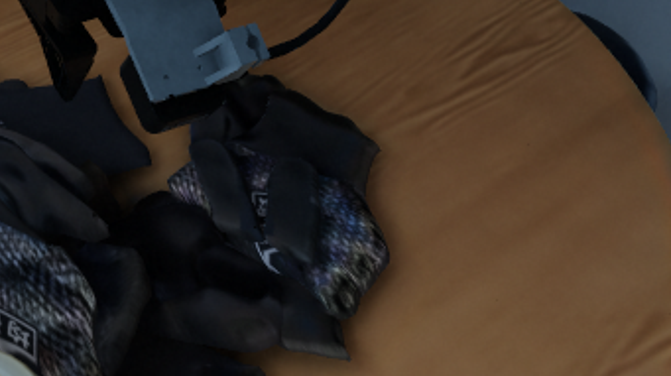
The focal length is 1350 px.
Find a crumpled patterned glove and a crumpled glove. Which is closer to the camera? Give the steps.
Crumpled patterned glove: pixel (331, 231), depth ≈ 80.3 cm
Crumpled glove: pixel (38, 300), depth ≈ 69.6 cm
Depths: 69.6 < 80.3
Closer: crumpled glove
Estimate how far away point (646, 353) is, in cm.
83.5
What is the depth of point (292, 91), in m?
0.863
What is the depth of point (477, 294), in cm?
83.2
